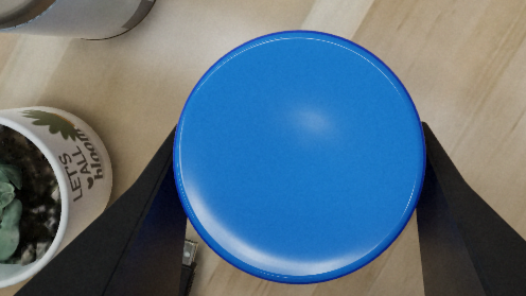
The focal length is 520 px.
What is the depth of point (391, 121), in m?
0.127
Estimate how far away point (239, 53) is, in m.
0.128
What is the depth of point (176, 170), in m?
0.126
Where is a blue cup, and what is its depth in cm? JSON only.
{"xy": [303, 117], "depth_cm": 12.8}
